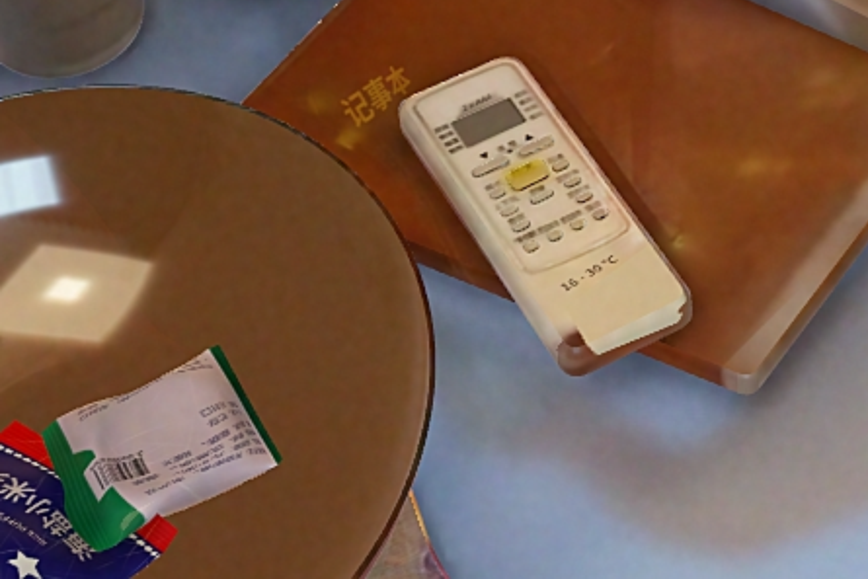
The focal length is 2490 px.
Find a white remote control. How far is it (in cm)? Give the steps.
Location: (601, 256)
Endpoints: (484, 253), (603, 173)
Apparent size = √((603 − 484)² + (253 − 173)²) = 143 px
True size ≈ 5.6 cm
Distance = focal length × true size ÷ apparent size = 2490 × 5.6 ÷ 143 = 97.5 cm
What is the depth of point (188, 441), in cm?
89.5
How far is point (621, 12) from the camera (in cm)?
105.1
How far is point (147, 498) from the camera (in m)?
0.875
